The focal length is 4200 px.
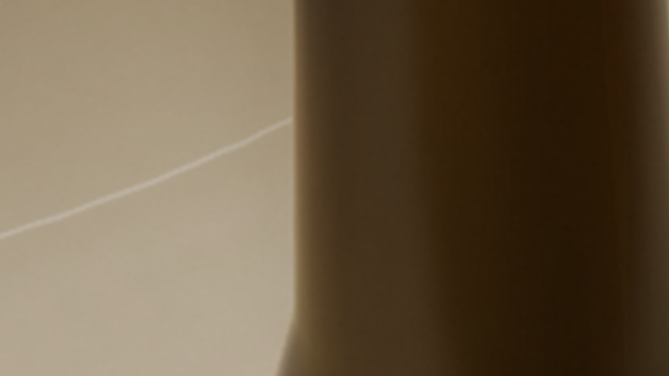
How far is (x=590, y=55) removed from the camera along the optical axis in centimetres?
35.0

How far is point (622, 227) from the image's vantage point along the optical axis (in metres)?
0.358

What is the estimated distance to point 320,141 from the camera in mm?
359

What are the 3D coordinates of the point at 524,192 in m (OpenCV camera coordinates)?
(0.016, 0.000, 0.352)

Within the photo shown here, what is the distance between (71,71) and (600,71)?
1.079 ft

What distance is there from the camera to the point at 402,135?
0.352 meters

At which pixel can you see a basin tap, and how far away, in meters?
(533, 164), 0.351 meters

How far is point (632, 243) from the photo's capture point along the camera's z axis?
359 mm

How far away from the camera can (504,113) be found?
349 millimetres

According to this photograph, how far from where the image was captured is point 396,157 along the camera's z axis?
35.3 centimetres

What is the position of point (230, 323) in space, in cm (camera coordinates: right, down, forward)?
(-1.6, 2.1, 65.4)

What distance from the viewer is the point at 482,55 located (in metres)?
0.347
